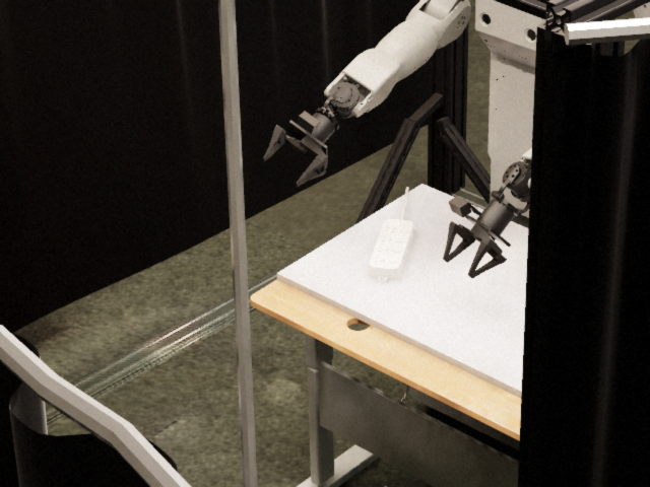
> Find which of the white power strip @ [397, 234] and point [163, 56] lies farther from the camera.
point [163, 56]
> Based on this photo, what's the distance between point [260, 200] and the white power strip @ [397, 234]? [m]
1.42
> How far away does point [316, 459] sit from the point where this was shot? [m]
4.72
